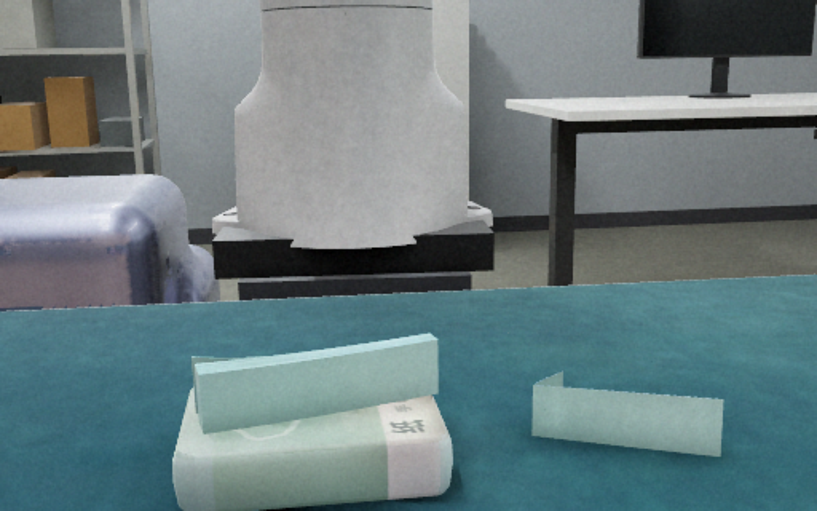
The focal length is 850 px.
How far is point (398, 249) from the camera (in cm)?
51.7
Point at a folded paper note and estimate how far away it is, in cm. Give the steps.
Pixel: (586, 412)
Edge pixels: (533, 402), (722, 424)
Apparent size = √((722 − 533)² + (424 − 402)²) = 190 px
Actual size ≈ 6.0 cm
Depth = focal length × actual size ÷ apparent size = 850 × 6.0 ÷ 190 = 26.8 cm
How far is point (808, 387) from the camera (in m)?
0.327
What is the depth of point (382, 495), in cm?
24.5
